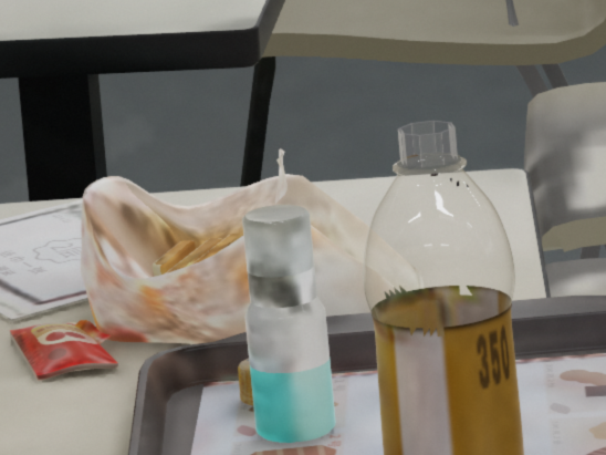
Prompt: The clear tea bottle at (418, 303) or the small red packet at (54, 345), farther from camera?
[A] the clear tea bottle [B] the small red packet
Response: [B]

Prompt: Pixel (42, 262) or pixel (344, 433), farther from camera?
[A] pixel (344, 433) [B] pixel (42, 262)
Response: [B]

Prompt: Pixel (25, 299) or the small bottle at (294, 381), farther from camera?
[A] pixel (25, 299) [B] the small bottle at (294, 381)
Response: [A]

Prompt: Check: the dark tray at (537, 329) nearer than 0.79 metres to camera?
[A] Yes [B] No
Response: [B]

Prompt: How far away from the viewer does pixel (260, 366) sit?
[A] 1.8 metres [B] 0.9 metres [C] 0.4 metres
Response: [A]

